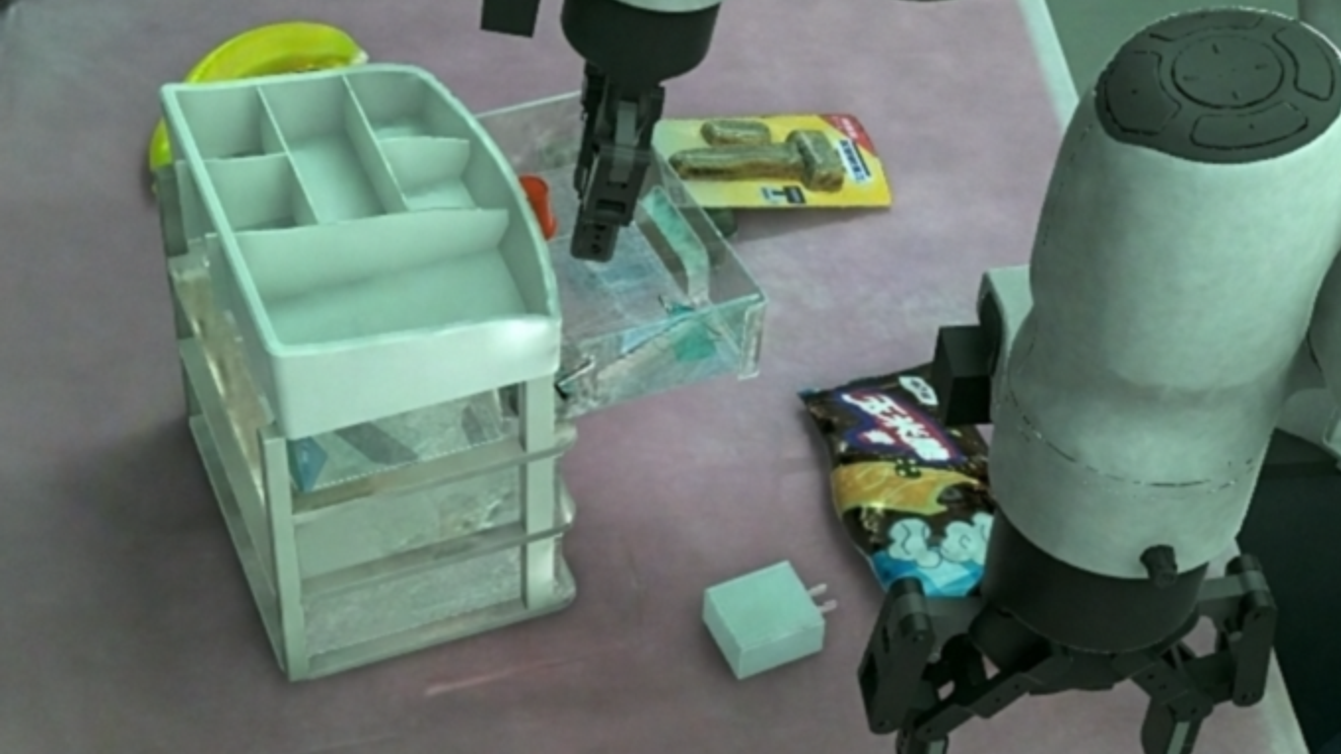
How wide does the hand have to open to take the white charger plug? Use a full sentence. -> A grasp on the white charger plug requires a jaw opening of about 0.06 m.
distance from camera to the white charger plug? Use a full sentence. -> Relative to the camera, the white charger plug sits at a depth of 1.39 m.
